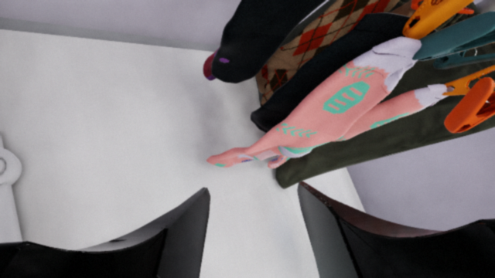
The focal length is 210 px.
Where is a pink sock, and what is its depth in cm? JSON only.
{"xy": [312, 131], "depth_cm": 28.8}
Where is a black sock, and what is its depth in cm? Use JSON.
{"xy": [245, 43], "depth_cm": 27.1}
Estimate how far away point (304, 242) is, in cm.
58.0
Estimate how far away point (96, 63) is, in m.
0.428
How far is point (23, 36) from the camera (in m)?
0.374
